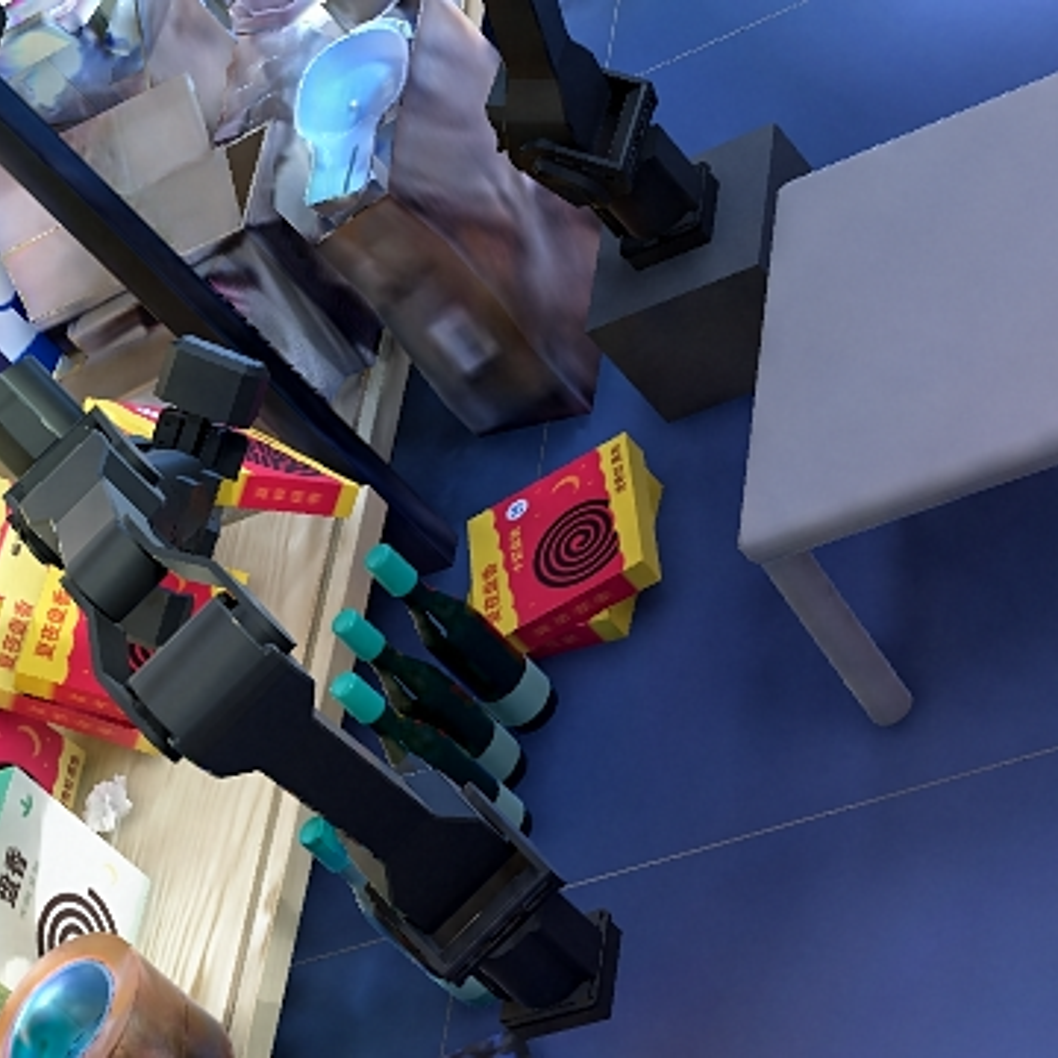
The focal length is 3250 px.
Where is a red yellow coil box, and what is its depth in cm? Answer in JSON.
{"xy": [603, 501], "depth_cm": 220.9}
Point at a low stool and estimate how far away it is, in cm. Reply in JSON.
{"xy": [953, 242], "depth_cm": 192.7}
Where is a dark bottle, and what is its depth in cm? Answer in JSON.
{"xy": [468, 633], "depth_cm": 212.1}
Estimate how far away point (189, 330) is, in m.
2.202
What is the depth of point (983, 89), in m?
2.305
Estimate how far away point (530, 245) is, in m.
2.354
